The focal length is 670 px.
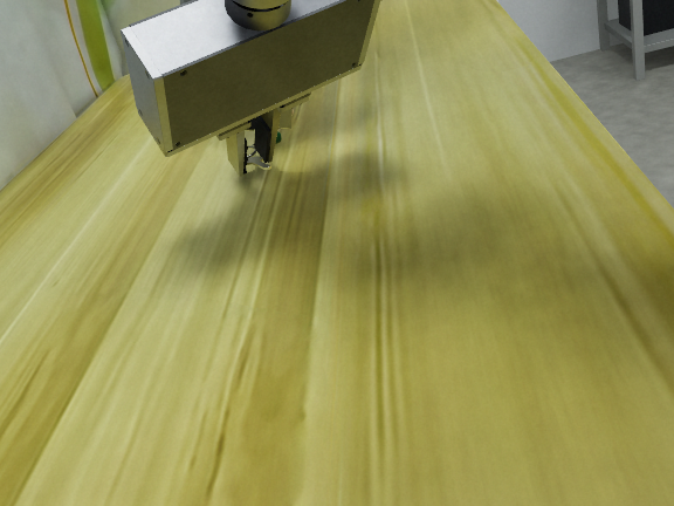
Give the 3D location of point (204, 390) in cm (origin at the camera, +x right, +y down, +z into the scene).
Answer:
(-6.7, 6.9, 33.4)

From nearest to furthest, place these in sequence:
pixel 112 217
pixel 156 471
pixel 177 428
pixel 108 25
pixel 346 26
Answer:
pixel 156 471 → pixel 177 428 → pixel 346 26 → pixel 112 217 → pixel 108 25

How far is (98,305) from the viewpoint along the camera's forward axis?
0.441m

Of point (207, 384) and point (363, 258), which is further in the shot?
point (363, 258)

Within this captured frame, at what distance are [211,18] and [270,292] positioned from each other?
0.170m

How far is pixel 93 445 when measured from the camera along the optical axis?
0.319m

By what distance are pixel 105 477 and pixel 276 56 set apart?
27.1 centimetres

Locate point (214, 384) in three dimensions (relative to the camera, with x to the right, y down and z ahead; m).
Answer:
(-0.062, 0.067, 0.336)

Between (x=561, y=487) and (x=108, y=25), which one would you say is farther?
(x=108, y=25)

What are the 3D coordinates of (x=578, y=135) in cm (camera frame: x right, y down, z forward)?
(16.4, -8.0, 46.7)

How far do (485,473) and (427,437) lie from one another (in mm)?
29

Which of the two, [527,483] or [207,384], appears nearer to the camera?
[527,483]

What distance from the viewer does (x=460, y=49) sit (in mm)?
713

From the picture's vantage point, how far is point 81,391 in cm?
36.0

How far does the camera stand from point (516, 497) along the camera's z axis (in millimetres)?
239

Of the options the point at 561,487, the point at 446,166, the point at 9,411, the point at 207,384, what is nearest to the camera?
the point at 561,487

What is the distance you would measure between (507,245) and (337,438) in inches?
6.09

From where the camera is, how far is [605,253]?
0.346m

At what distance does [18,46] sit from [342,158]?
52.0 centimetres

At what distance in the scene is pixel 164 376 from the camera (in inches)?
13.88

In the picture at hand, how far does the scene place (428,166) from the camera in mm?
488

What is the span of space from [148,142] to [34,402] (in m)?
0.432

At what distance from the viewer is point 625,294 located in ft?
1.035
